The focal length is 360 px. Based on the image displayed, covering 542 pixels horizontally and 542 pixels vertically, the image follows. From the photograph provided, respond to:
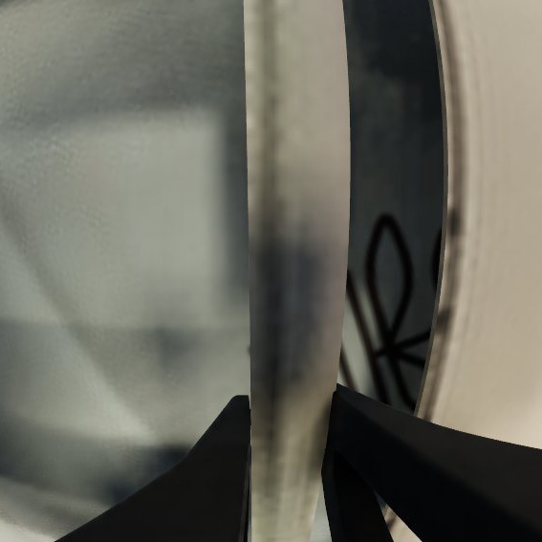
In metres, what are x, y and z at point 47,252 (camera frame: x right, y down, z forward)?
(-0.077, -0.005, 0.106)

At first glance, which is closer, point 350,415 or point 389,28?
point 350,415

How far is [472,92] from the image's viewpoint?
5.1 centimetres

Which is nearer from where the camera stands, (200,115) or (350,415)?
(350,415)

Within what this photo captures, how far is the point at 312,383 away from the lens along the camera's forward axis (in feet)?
0.197

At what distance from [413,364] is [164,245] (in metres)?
0.102

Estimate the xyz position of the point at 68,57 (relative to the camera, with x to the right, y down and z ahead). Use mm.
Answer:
(-68, -73, 92)

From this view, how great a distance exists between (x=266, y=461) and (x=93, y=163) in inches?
3.92

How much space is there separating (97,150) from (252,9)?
0.077 m

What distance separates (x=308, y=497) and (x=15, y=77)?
0.157 meters

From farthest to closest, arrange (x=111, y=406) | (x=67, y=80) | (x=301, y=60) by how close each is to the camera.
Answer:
(x=111, y=406), (x=67, y=80), (x=301, y=60)

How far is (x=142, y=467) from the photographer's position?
12.9 centimetres

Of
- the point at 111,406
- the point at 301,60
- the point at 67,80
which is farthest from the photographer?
the point at 111,406

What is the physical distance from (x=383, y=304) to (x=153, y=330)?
0.080 metres

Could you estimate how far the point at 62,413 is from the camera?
0.121 metres

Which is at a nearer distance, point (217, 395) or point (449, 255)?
point (449, 255)

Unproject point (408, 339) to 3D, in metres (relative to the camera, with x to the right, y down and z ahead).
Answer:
(0.052, 0.026, 0.125)

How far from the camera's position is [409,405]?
0.132 metres

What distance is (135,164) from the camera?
0.103m

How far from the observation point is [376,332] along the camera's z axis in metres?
0.123

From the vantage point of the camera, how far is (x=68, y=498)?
0.132m

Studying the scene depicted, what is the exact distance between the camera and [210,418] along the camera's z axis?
125mm

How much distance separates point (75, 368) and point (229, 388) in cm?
5.9
